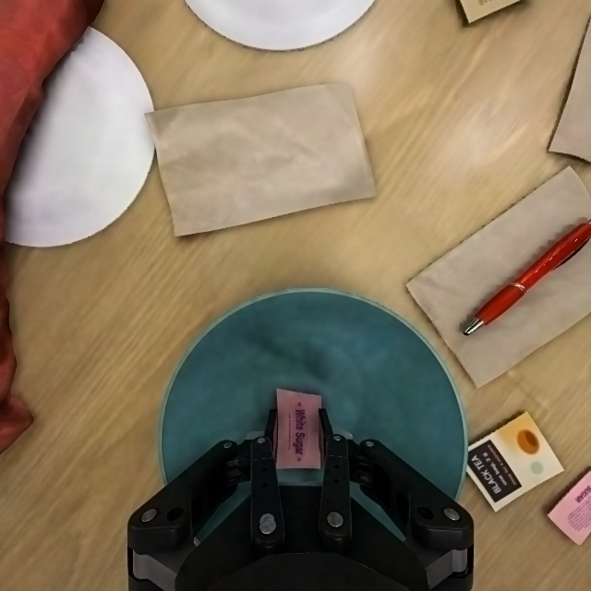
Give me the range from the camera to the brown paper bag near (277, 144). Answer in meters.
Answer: Close to 0.196 m.
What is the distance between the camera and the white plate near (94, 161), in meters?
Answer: I'd estimate 0.190 m.
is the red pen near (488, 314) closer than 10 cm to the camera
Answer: nope
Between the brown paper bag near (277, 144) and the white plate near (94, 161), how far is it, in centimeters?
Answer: Around 14.6 cm, point to point.
